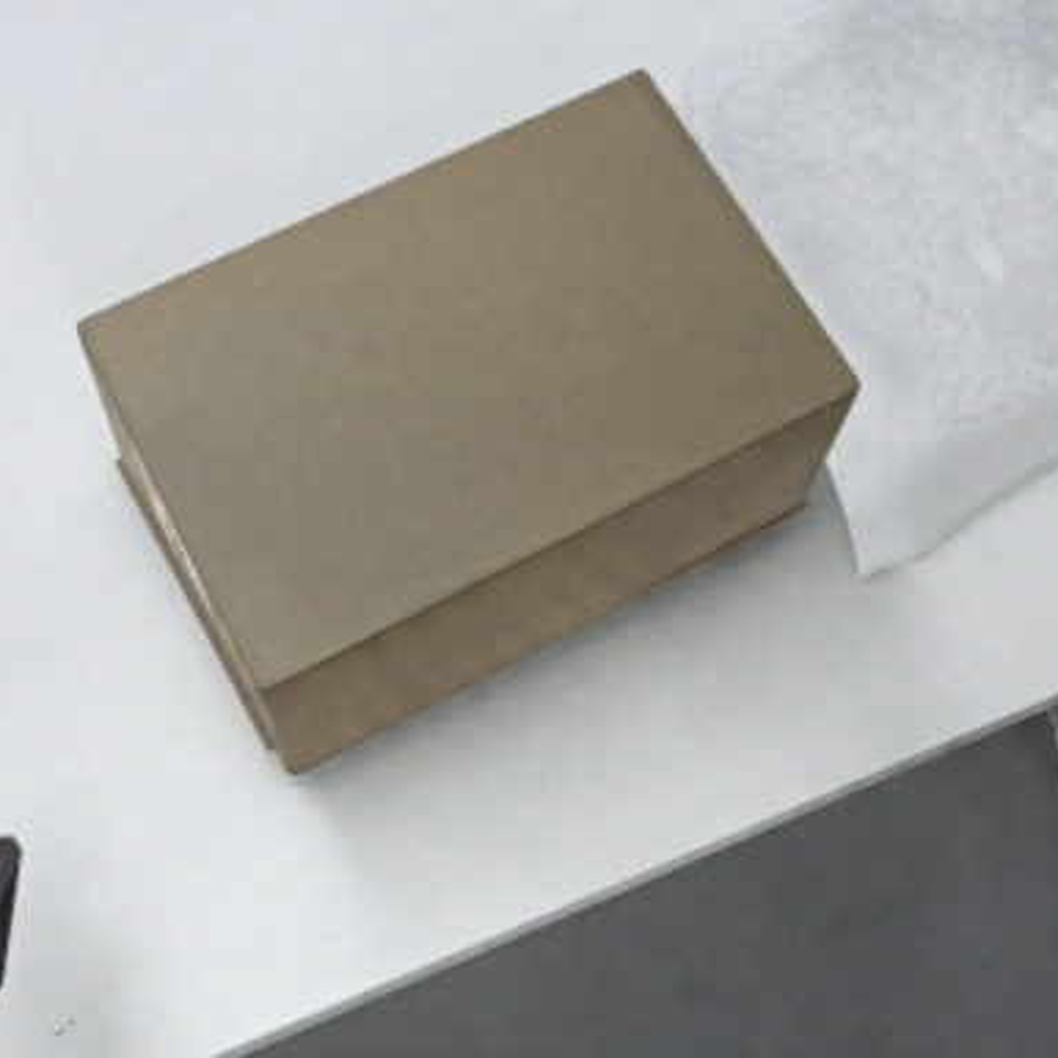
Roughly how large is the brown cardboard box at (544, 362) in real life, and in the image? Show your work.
True size: about 22.6 cm
Endpoints: (165, 560), (768, 246)
Size in pixels = sqrt((768 - 165)^2 + (560 - 246)^2) = 680 px
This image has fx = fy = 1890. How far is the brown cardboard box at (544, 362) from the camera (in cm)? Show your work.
Distance = focal length * true size / size in pixels = 1890 * 22.6 / 680 = 62.8 cm
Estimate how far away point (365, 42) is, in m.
0.795
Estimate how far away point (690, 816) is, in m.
0.676
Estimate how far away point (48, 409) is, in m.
0.725
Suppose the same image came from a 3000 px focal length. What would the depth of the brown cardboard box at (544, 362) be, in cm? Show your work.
Distance = focal length * true size / size in pixels = 3000 * 22.6 / 680 = 99.7 cm
